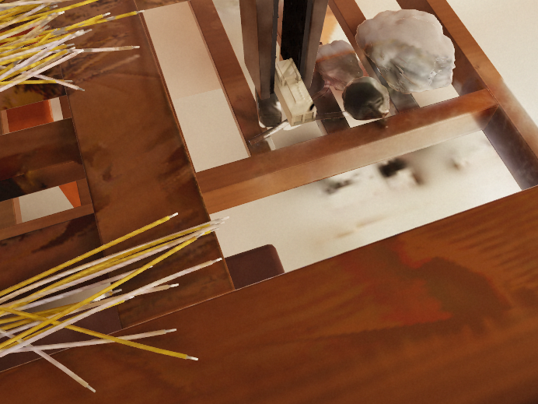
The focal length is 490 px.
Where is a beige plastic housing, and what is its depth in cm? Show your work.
Pixel: (297, 92)
Opposite edges: (276, 61), (306, 122)
Size in the image = √((306 − 276)² + (122 − 61)²) = 68 px
True size ≈ 2.9 cm
Distance from the camera = focal length × true size / size in the image = 490 × 2.9 / 68 = 20.9 cm
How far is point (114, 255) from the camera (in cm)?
19.4
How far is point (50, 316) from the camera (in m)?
0.183
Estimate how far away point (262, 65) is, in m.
0.197
